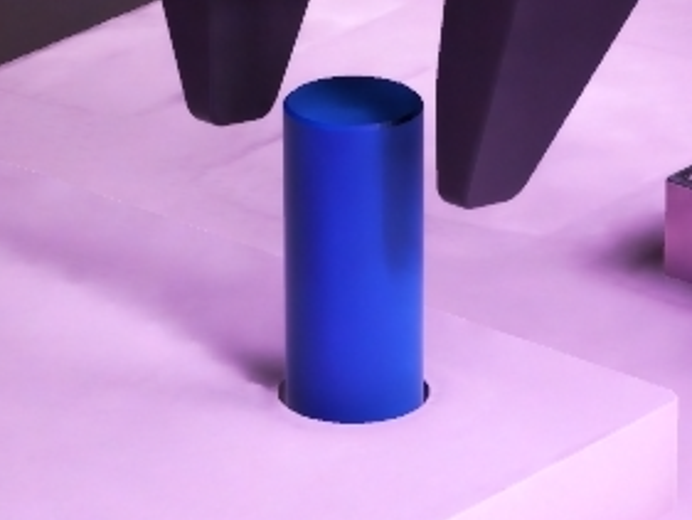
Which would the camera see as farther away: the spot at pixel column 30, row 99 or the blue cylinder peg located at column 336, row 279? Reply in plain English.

Between the blue cylinder peg located at column 336, row 279 and the spot at pixel column 30, row 99, the one that lies farther from the camera is the spot at pixel column 30, row 99.

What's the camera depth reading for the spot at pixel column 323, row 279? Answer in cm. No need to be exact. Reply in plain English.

The distance between the lens and the spot at pixel column 323, row 279 is 72 centimetres.

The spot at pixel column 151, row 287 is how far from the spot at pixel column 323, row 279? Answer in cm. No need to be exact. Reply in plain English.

Taking depth into account, the spot at pixel column 323, row 279 and the spot at pixel column 151, row 287 are 5 centimetres apart.

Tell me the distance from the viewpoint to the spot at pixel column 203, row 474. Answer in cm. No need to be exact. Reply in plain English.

The distance from the camera to the spot at pixel column 203, row 474 is 71 centimetres.

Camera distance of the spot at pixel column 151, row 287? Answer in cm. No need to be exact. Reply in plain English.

Relative to the camera, the spot at pixel column 151, row 287 sits at a depth of 76 centimetres.

